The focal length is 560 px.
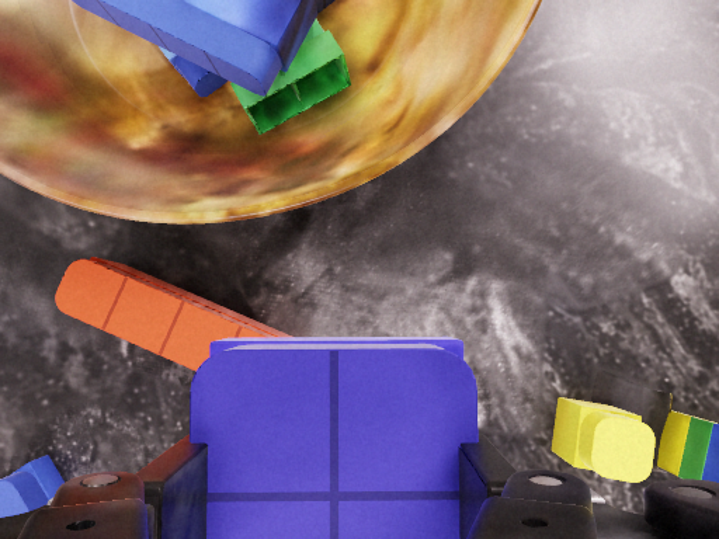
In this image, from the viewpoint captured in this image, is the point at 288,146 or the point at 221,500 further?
the point at 288,146

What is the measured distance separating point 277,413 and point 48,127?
9.87 inches

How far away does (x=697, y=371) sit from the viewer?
1.058 ft

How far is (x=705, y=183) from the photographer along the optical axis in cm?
33.3

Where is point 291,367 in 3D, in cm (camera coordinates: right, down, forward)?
(-1.4, 2.1, 11.9)

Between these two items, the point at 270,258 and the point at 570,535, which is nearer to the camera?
the point at 570,535

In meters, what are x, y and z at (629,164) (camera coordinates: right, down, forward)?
(0.162, -0.063, 0.336)

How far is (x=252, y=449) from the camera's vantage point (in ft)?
0.386

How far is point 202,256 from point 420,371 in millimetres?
247

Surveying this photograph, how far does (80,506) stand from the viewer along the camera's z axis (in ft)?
0.200

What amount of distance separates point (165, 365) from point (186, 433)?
0.136 feet

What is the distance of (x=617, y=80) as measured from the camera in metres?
0.341

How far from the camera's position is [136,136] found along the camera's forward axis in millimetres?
322

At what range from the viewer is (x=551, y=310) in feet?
1.079

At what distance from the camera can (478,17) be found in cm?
28.6

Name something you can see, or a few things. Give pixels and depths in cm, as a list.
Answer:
- small yellow toy brick (601, 438): 26.7 cm
- green toy brick (311, 77): 33.9 cm

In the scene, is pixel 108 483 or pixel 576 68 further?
pixel 576 68

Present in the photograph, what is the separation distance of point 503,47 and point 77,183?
20.5cm
